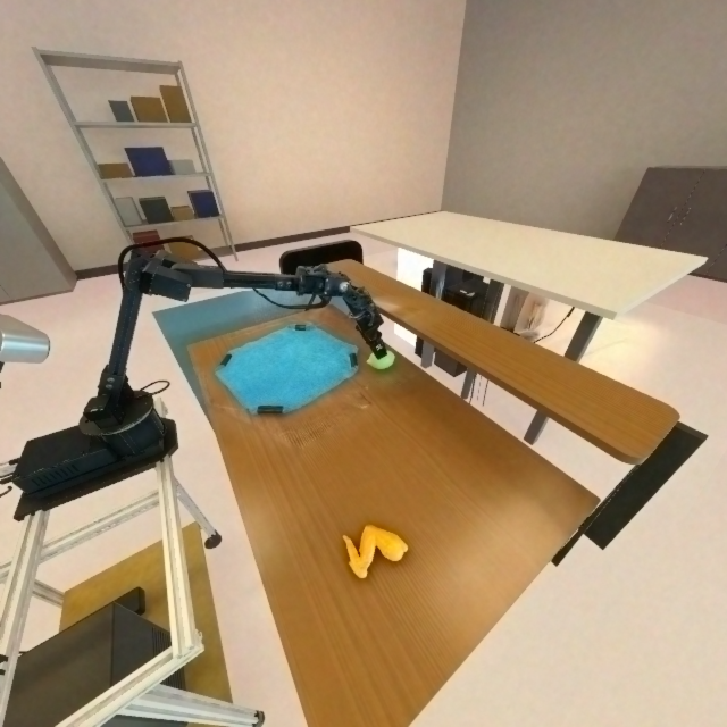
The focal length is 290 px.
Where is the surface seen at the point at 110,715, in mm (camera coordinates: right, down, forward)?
(-274, 381, 309)

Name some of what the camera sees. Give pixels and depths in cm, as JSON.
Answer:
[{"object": "blue cloth", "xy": [298, 376], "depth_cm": 62.8}, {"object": "chicken wing", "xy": [392, 546], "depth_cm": 33.8}]

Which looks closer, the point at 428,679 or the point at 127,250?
the point at 428,679

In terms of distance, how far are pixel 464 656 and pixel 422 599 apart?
0.183 ft

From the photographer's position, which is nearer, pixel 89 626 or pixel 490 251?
pixel 89 626

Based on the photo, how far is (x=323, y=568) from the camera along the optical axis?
340mm

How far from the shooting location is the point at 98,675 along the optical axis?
445 millimetres

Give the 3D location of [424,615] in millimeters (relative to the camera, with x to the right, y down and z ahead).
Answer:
(65, 268, 304)

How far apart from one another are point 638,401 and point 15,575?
0.871 metres

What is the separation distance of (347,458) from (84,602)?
914 millimetres

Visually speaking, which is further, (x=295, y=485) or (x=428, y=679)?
(x=295, y=485)

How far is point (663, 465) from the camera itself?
0.352m

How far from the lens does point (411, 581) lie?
1.077 feet

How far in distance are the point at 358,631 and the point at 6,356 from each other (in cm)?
38.9

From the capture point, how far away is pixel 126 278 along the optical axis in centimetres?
38.6

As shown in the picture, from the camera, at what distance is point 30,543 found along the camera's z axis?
41.8 centimetres

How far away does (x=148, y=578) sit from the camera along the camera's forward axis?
2.620ft

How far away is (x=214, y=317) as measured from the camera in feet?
2.798
